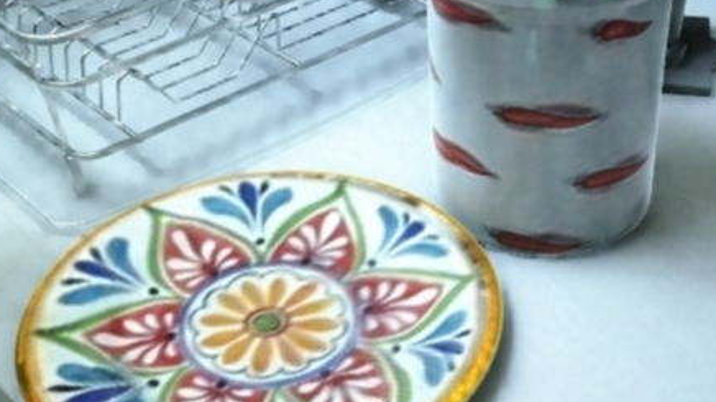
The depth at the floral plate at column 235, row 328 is 0.63 meters.
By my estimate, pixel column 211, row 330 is 0.63 meters from the camera.
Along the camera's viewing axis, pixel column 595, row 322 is 0.62 meters out.
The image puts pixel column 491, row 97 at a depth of 0.61 meters.
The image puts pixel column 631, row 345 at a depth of 0.60 meters.
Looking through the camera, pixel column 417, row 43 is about 0.89 meters away.
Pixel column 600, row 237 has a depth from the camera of 0.66 meters.
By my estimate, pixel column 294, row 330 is 0.62 meters from the camera.
